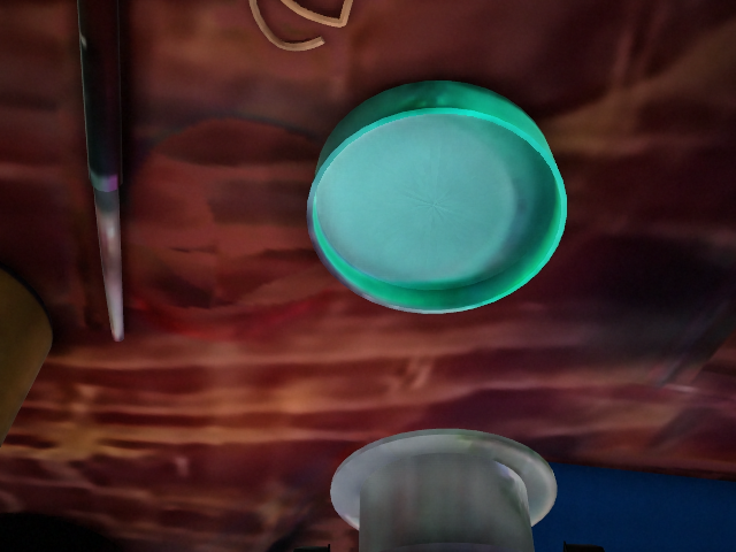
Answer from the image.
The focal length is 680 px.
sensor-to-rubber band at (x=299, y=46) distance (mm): 158
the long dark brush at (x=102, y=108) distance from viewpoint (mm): 163
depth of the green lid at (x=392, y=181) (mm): 175
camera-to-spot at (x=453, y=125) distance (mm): 163
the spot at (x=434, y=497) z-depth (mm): 147
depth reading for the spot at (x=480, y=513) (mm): 144
